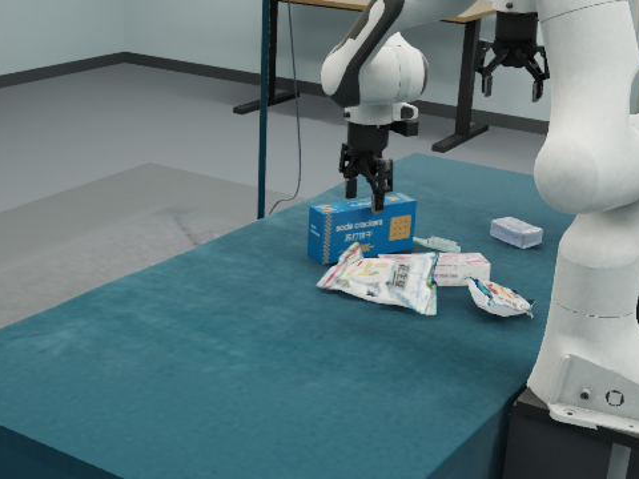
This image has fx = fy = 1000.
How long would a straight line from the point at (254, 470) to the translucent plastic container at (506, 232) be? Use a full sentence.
A string stretched from the point at (254, 470) to the translucent plastic container at (506, 232) would measure 0.9 m.
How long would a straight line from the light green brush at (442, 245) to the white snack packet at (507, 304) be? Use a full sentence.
A string stretched from the light green brush at (442, 245) to the white snack packet at (507, 304) would measure 0.3 m.
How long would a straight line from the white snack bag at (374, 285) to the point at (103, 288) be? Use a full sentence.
A string stretched from the white snack bag at (374, 285) to the point at (103, 288) would measure 0.5 m.
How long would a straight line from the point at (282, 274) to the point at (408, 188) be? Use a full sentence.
A string stretched from the point at (282, 274) to the point at (408, 188) would measure 0.6 m.
